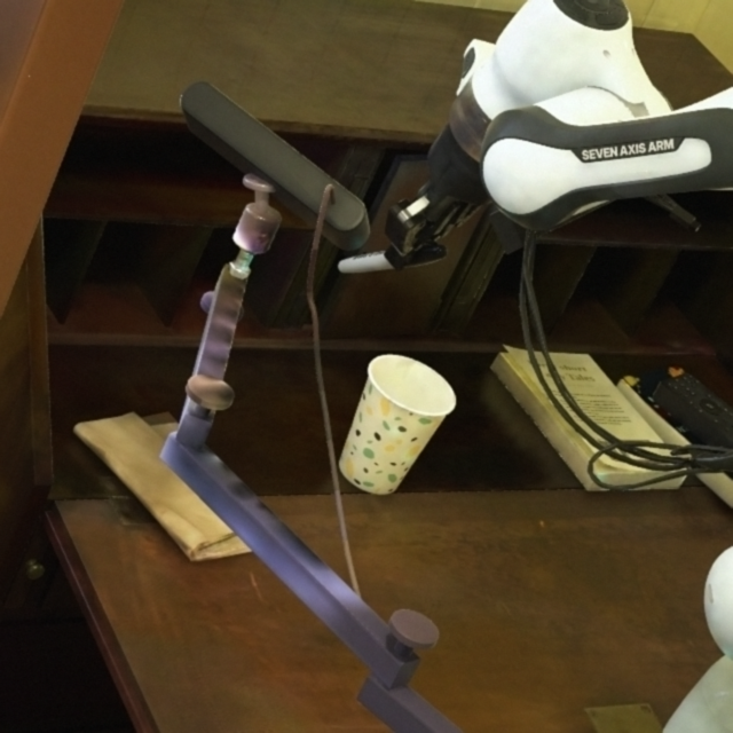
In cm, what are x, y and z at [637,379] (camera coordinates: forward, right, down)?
(286.8, 28.9, 1.4)

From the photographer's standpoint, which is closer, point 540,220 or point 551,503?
point 540,220

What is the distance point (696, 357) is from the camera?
3.031m

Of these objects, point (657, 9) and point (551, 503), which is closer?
point (551, 503)

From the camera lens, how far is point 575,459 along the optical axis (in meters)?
2.717

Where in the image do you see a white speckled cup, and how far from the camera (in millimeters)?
(409, 396), 2560 millimeters

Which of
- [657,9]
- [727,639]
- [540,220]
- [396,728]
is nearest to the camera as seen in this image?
[396,728]

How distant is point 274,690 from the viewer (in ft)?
7.514

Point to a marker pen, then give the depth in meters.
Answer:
(375, 259), 2.466 meters

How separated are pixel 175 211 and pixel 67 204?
0.390 feet

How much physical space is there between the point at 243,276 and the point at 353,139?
1.795 ft

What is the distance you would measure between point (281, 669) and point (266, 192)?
1.603 feet

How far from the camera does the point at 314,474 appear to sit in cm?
252.8

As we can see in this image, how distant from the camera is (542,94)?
87.53 inches

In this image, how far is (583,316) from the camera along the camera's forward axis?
2990mm

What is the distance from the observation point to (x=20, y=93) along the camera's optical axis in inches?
49.52

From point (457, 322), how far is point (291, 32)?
366mm

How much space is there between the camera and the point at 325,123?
2546 mm

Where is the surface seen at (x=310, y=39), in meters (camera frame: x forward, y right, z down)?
(2.685, -0.055, -0.326)
